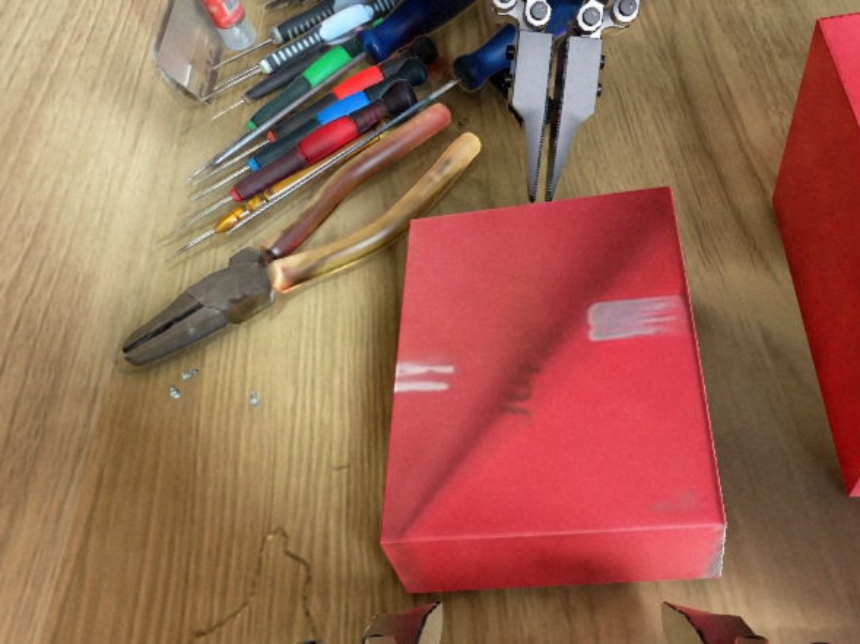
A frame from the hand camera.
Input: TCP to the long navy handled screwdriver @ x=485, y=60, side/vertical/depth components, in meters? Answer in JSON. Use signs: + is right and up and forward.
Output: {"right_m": -0.025, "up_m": 0.212, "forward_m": 0.155}
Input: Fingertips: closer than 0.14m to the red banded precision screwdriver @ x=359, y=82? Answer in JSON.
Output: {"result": false}
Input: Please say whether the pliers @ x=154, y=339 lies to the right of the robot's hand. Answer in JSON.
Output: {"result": false}
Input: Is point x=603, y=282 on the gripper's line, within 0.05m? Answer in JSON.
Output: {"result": false}
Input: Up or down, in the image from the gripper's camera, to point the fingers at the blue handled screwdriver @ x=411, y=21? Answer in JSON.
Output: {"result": "up"}
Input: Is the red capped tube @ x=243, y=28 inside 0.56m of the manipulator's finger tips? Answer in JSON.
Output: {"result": true}
